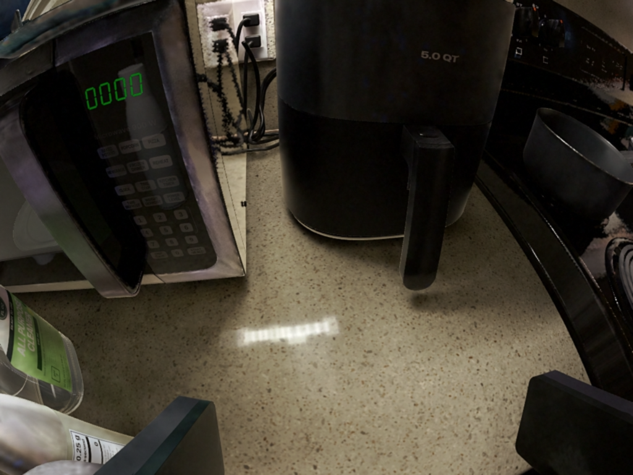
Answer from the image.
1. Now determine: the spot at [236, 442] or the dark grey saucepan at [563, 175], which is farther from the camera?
dark grey saucepan at [563, 175]
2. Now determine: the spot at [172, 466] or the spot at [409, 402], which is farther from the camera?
spot at [409, 402]
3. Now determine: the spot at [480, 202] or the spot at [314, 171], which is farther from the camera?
spot at [480, 202]
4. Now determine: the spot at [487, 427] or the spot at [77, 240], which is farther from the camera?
spot at [487, 427]
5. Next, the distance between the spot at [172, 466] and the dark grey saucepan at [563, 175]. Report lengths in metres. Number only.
0.445
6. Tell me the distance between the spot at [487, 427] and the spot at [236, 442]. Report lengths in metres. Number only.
0.227
